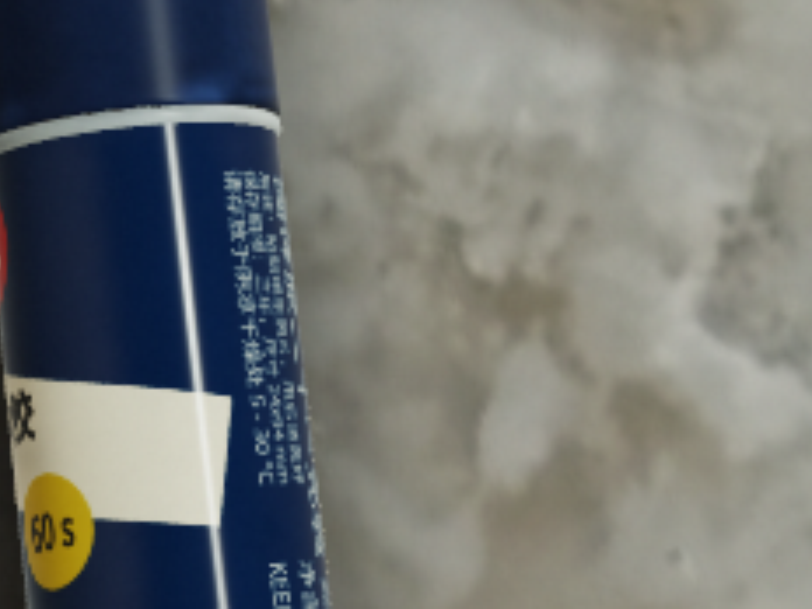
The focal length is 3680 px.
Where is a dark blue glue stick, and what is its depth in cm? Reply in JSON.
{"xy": [138, 509], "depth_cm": 29.7}
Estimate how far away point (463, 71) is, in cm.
33.2
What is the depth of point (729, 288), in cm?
33.1
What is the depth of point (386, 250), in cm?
32.8
